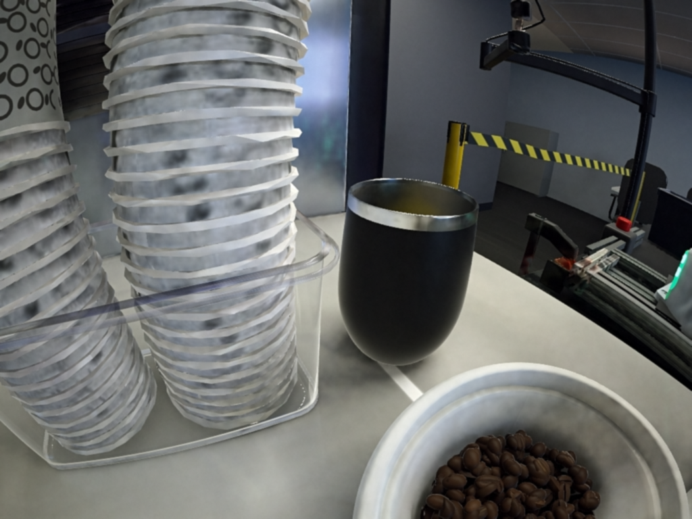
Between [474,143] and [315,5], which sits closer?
[315,5]

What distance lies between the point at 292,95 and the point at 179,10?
0.058m

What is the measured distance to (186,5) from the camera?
0.061 m

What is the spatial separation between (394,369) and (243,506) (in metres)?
0.133

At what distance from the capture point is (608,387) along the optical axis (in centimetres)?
16.6

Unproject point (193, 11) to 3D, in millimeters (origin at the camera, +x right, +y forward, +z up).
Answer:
(-47, 64, 77)

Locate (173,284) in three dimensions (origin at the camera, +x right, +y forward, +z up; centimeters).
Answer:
(-6.7, 10.5, -1.0)

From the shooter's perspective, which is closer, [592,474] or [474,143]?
[592,474]

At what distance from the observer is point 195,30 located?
0.066 m

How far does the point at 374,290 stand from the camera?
16.6 centimetres

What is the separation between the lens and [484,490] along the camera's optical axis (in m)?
0.097

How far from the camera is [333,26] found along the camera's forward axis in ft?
1.110

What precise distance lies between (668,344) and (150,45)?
20.39 inches

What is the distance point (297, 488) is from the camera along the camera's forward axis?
122 mm

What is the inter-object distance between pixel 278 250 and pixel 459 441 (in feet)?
0.433

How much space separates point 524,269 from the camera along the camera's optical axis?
17.78 inches

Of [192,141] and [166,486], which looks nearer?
[192,141]
